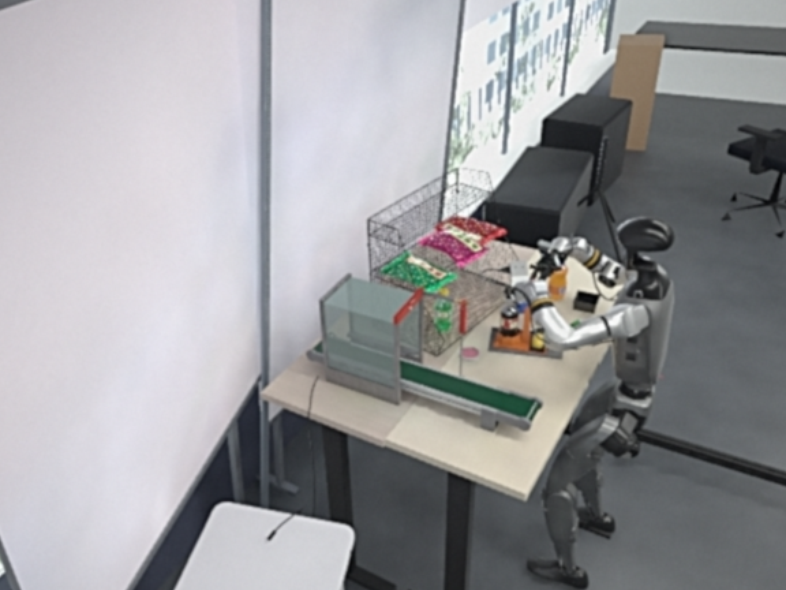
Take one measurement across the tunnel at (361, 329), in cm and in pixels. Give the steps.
Physical span ~ 33.9 cm
Endpoints: (319, 315), (424, 351)
Apparent span = sqrt((424 - 319)**2 + (351 - 315)**2) = 111 px
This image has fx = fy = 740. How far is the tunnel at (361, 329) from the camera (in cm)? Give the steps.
Distance = focal length * physical span / apparent span = 740 * 33.9 / 111 = 226.0 cm
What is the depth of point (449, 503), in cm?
209.1
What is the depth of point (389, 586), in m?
2.508
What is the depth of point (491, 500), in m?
2.828
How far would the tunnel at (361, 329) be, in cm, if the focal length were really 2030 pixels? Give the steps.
Distance = focal length * physical span / apparent span = 2030 * 33.9 / 111 = 620.0 cm
